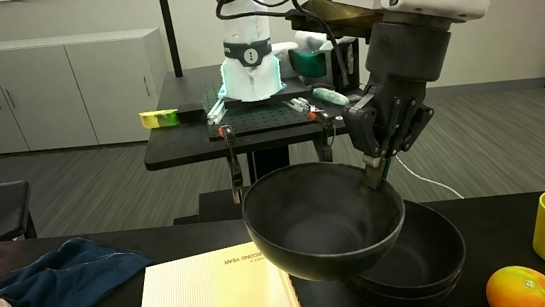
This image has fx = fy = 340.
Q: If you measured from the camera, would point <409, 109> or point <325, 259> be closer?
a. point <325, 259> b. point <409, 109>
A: a.
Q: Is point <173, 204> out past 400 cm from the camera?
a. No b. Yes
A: a.
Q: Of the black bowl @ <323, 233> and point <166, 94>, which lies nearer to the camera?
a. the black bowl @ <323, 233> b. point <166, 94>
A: a.
